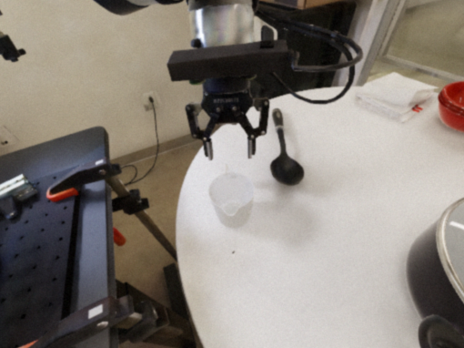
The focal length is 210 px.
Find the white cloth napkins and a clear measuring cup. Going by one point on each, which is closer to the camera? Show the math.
White cloth napkins: pixel (416, 106), depth ≈ 57.8 cm
Clear measuring cup: pixel (229, 198), depth ≈ 44.1 cm
Depths: 44.1 < 57.8
Closer to the camera: clear measuring cup
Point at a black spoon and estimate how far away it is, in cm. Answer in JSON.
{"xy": [283, 163], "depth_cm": 49.3}
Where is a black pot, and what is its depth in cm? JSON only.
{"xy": [438, 317], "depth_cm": 20.9}
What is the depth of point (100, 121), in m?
1.388
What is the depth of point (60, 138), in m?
0.434
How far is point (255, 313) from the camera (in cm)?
31.1
